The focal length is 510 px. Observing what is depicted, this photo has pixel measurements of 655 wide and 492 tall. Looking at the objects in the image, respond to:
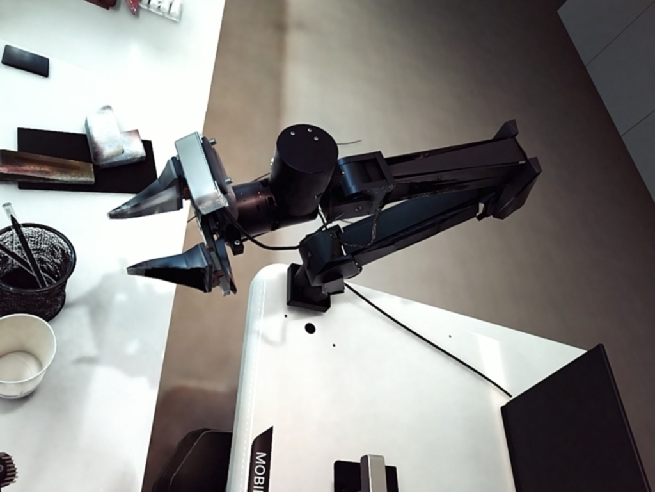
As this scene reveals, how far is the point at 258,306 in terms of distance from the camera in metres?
0.783

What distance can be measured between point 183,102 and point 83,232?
34.0 cm

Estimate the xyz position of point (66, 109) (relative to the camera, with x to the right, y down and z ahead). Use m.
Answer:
(-0.411, -0.214, 0.806)

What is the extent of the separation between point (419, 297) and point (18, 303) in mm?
1636

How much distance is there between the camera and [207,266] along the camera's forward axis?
46.9cm

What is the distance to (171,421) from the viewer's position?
135.0 centimetres

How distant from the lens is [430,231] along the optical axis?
716 mm

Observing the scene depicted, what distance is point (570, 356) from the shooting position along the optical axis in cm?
106.1

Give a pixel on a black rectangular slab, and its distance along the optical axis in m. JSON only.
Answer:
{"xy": [11, 59], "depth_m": 0.798}

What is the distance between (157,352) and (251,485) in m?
0.208

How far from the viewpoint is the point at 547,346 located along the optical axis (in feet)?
3.424

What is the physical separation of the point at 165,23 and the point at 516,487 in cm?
106.2

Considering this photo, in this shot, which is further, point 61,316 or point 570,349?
point 570,349

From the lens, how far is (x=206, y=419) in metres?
1.394

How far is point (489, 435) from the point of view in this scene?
85.1 centimetres

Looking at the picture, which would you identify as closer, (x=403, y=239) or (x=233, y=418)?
(x=403, y=239)

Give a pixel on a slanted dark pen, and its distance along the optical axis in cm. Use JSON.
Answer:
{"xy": [41, 282], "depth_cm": 60.5}

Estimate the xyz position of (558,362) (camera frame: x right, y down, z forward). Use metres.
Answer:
(0.467, 0.234, 1.032)

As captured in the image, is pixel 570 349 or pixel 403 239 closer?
pixel 403 239
